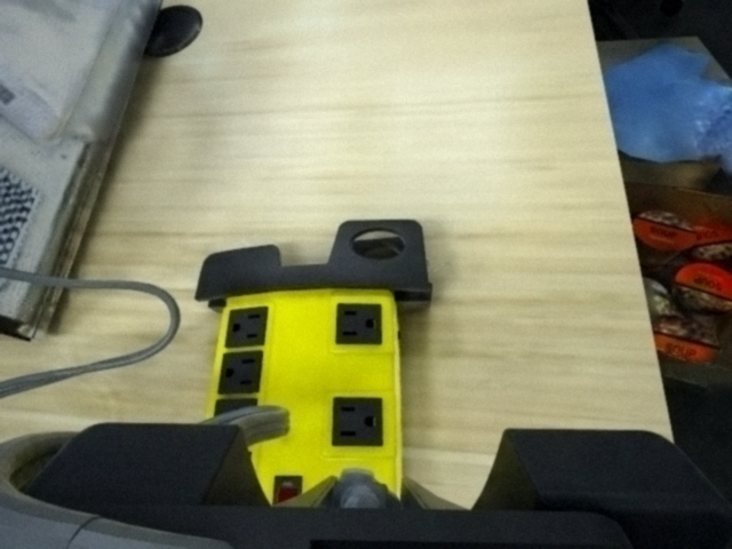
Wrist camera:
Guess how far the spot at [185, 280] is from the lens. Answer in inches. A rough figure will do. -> around 13 inches
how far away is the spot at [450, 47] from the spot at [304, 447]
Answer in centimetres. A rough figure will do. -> around 38 centimetres
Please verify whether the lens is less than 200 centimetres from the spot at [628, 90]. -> yes
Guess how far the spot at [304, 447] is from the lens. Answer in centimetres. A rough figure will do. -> around 22 centimetres
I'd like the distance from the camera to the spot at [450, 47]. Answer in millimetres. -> around 395 millimetres
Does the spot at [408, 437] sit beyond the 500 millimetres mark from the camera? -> no
